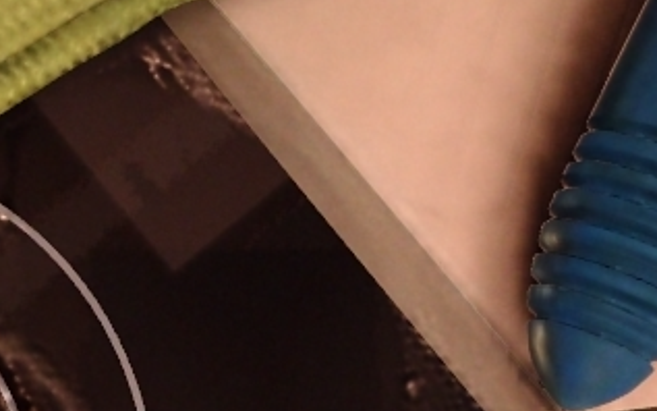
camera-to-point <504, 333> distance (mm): 158
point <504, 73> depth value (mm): 163
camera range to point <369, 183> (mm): 159
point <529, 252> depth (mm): 160
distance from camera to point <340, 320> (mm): 152
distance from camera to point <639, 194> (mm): 147
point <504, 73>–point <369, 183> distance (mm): 24
